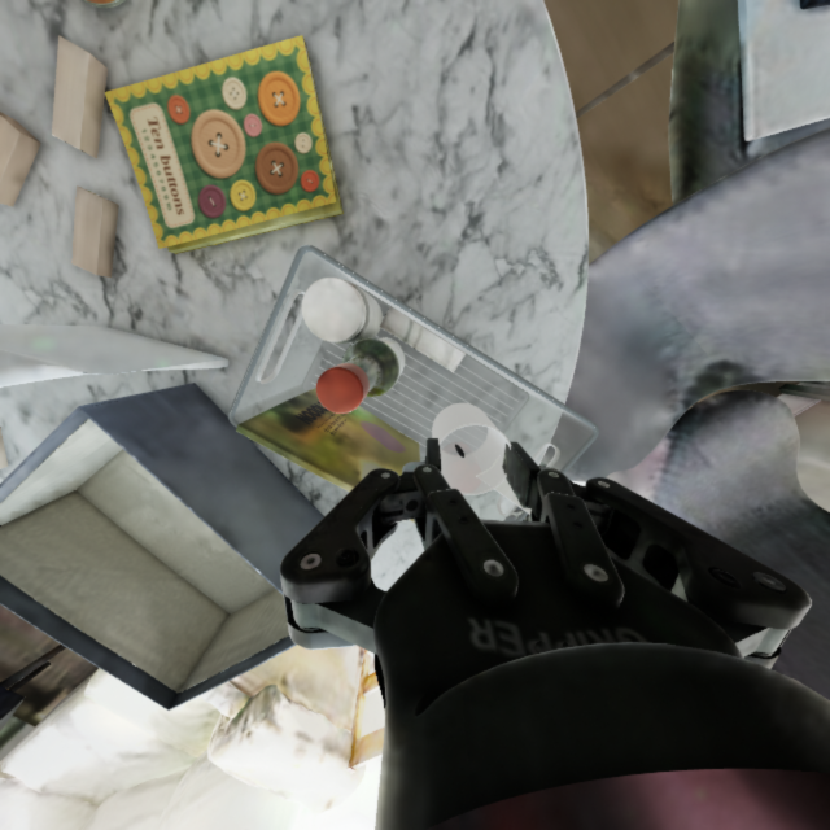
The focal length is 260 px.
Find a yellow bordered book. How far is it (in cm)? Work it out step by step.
Position in the image: (265, 170)
Edges: (136, 177), (324, 124)
Apparent size = √((324 − 136)² + (177 − 124)²) = 195 px
Physical size ≈ 19.1 cm
Distance from the camera = focal length × physical size ÷ apparent size = 260 × 19.1 ÷ 195 = 25.5 cm
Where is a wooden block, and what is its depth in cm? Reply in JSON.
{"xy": [79, 116], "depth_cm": 24.1}
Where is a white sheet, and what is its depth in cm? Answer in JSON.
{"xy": [51, 344], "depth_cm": 21.8}
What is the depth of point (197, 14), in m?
0.231
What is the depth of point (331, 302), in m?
0.201
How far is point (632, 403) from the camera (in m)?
0.621
